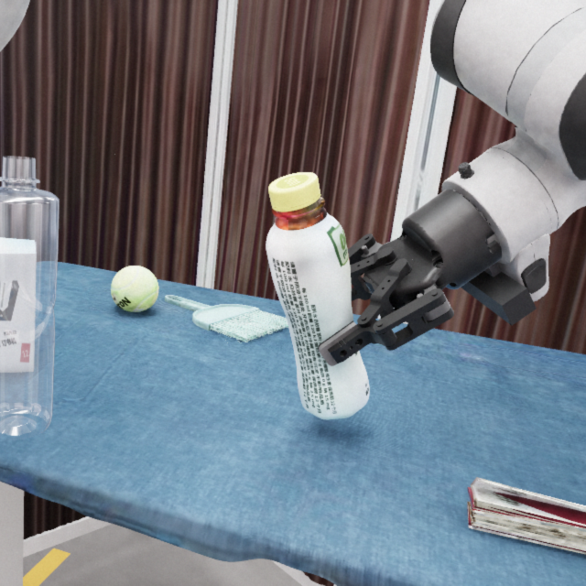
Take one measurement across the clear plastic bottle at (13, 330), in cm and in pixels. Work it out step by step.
Actual size ≈ 23.0 cm
Opposite edges: (11, 440), (18, 156)
Size in pixels = √((18 - 11)² + (440 - 156)²) = 284 px
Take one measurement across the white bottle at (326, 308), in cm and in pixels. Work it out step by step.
Actual size ≈ 5.5 cm
Opposite edges: (285, 317), (351, 303)
Size in pixels = √((351 - 285)² + (317 - 303)²) = 67 px
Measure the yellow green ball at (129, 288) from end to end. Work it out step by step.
Actual size ≈ 6.6 cm
Opposite edges: (111, 288), (159, 288)
Size in pixels = 159 - 111 = 48 px
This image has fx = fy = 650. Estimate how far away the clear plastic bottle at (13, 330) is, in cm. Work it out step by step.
Distance from the camera = focal length · actual size / size in pixels = 650 · 23.0 / 284 = 52.6 cm
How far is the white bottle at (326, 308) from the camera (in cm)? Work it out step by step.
Distance from the camera = focal length · actual size / size in pixels = 650 · 5.5 / 67 = 53.4 cm
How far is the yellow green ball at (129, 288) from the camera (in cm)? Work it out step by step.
Distance from the camera = focal length · actual size / size in pixels = 650 · 6.6 / 48 = 89.4 cm
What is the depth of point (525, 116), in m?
0.477
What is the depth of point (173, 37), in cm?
127.5
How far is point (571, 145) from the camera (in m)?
0.462
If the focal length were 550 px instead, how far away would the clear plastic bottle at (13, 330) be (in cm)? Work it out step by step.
Distance from the camera = focal length · actual size / size in pixels = 550 · 23.0 / 284 = 44.5 cm
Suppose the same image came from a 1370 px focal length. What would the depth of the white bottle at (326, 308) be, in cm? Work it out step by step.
Distance from the camera = focal length · actual size / size in pixels = 1370 · 5.5 / 67 = 112.5 cm
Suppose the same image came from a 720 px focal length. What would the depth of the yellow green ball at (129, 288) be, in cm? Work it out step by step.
Distance from the camera = focal length · actual size / size in pixels = 720 · 6.6 / 48 = 99.0 cm
